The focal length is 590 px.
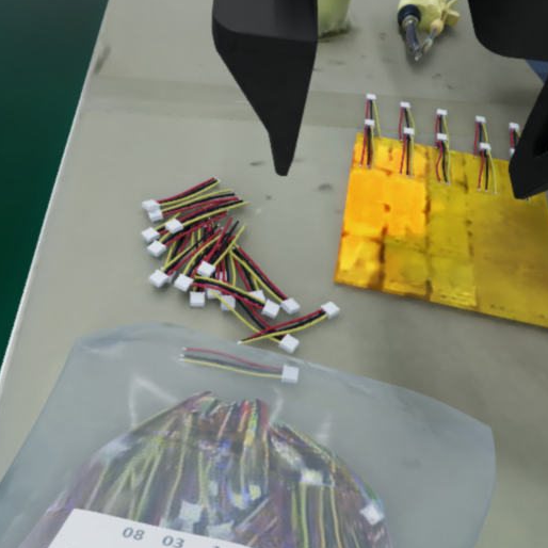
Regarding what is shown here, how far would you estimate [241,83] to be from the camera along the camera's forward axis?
126mm

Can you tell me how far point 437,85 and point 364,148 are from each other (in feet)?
0.409

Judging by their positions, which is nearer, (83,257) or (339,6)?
(83,257)

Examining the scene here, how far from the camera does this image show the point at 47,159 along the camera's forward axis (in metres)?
0.341

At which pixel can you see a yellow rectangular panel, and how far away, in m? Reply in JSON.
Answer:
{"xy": [456, 199], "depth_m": 0.343}

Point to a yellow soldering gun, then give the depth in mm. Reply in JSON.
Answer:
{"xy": [429, 18], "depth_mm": 511}

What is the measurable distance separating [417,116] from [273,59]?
0.320m

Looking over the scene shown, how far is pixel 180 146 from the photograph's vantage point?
0.352 m

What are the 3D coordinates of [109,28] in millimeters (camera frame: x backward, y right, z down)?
(-451, -127, -189)

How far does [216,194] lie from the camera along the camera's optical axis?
1.062 feet

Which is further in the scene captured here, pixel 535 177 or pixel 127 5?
pixel 127 5

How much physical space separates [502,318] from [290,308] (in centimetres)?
10.5

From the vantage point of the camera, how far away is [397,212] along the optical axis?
328mm

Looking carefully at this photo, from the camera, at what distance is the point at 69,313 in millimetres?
253

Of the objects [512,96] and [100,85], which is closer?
[100,85]

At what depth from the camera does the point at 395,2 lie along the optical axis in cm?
56.1

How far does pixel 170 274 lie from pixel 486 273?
6.27 inches

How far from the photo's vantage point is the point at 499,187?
357mm

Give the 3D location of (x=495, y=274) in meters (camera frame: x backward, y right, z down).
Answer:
(-0.300, 0.113, 0.000)

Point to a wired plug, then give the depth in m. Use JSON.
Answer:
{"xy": [155, 246], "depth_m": 0.281}
